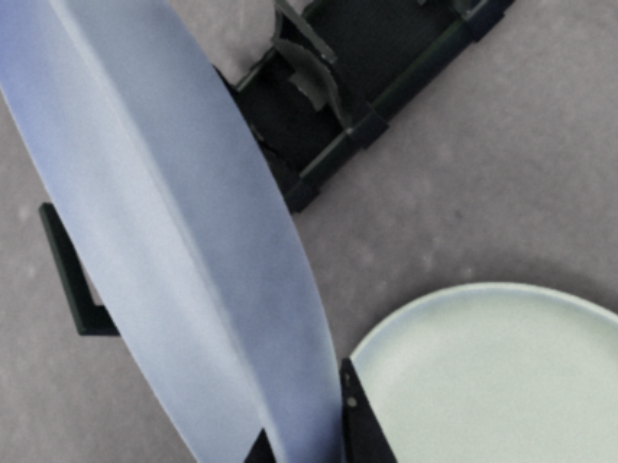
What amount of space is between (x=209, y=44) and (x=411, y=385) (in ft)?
1.081

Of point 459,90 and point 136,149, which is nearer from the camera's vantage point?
point 136,149

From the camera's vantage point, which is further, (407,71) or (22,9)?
(407,71)

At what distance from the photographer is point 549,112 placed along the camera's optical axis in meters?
0.259

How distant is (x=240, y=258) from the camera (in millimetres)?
65

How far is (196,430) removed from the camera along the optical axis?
0.201m

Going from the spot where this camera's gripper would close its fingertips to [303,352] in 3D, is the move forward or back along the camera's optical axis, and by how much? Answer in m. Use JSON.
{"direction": "back", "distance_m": 0.036}

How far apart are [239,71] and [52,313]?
11.46 inches

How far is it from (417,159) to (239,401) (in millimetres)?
183

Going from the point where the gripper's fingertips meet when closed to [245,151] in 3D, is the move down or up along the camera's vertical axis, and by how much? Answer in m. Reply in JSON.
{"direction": "up", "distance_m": 0.046}

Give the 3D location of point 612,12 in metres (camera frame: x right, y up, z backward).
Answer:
(0.169, 0.122, -0.251)

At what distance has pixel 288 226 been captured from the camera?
0.078 m

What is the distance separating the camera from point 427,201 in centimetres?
28.6

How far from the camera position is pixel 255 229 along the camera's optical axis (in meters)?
0.069

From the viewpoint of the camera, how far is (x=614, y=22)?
0.249 m

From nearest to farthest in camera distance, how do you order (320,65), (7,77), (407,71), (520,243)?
(7,77) → (520,243) → (407,71) → (320,65)

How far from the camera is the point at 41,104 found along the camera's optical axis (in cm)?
19.7

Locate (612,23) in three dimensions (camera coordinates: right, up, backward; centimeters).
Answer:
(16.8, 11.5, -25.0)

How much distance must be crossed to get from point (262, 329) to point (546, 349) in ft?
0.718

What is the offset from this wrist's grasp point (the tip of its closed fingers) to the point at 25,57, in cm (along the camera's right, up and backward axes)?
(-10.9, 9.9, -6.9)

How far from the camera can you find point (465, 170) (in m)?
0.278

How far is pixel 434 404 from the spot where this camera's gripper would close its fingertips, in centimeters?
17.7

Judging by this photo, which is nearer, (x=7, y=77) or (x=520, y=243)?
(x=7, y=77)

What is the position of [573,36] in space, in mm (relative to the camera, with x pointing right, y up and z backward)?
(151, 111, -259)

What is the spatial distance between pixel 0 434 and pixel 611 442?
0.517 metres

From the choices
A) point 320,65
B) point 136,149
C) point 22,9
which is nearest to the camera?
point 136,149

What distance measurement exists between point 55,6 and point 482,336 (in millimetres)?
246
